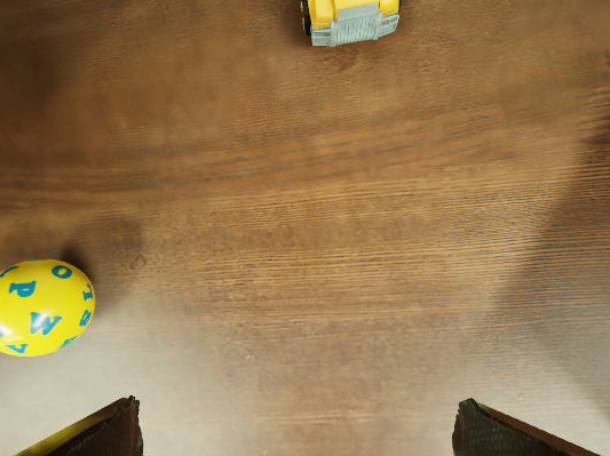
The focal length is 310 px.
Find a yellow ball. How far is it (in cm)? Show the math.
Location: (48, 311)
Edges: (34, 259), (34, 355)
Size in the image = 355 - 259 = 96 px
Physical size ≈ 6.1 cm
Distance = focal length × physical size / size in the image = 310 × 6.1 / 96 = 19.7 cm
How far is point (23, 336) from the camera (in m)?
0.186
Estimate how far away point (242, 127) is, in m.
0.233
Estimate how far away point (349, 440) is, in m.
0.215
